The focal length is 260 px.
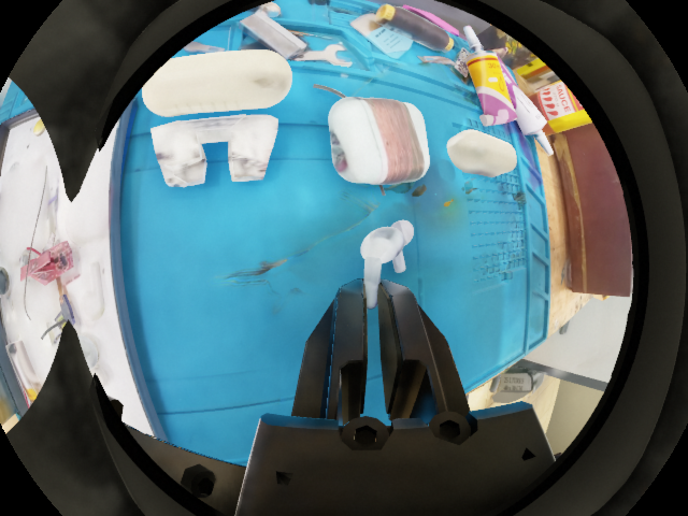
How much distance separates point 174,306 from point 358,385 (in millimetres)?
88

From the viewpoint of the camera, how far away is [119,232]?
86mm

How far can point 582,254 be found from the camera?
0.215 meters

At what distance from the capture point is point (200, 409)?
0.327 feet

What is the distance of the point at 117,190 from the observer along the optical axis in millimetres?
83

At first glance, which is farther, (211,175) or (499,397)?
(499,397)

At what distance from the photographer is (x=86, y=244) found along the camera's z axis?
7.8cm

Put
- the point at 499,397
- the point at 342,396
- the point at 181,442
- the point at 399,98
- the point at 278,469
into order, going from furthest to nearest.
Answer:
the point at 499,397
the point at 399,98
the point at 181,442
the point at 342,396
the point at 278,469

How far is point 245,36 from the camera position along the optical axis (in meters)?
0.104

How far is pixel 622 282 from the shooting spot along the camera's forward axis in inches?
6.49

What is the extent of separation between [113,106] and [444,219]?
0.157 m

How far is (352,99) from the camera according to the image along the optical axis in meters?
0.105

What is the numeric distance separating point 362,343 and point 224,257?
0.077 metres

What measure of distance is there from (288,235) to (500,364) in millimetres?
191

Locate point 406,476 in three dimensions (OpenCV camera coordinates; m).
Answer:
(0.006, 0.021, 0.019)

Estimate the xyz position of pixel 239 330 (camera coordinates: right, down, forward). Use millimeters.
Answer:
(-47, 32, 108)

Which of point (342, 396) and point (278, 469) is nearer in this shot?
point (278, 469)
